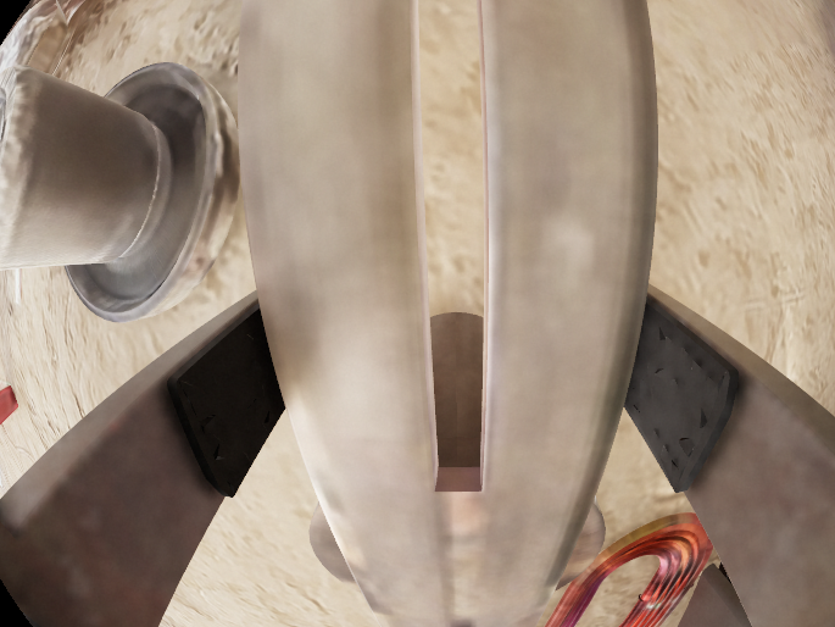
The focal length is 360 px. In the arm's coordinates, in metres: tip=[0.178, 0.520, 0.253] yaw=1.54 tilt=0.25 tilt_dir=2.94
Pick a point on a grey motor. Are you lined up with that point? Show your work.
Grey motor: pixel (122, 172)
Where the gripper would land: (442, 284)
Offset right in the picture: about -0.194 m
Offset up in the picture: about 0.083 m
Picture right, in the arm's axes = (cos(yaw), sin(yaw)) = (cos(1.54), sin(1.54)) = (0.031, 1.000)
Picture up, in the arm's axes = (-sin(yaw), cos(yaw)) = (-1.000, 0.031)
Move = offset right * picture right + offset up * picture up = -0.194 * (0.031, 1.000) + 0.083 * (-1.000, 0.031) = (-0.089, -0.191) m
New position = tip + move = (0.178, 0.520) + (-0.089, -0.191) = (0.089, 0.329) m
Length of the move = sqrt((-0.089)^2 + (-0.191)^2) = 0.211 m
Lined up (within 0.02 m)? 0.211 >= 0.02, so no
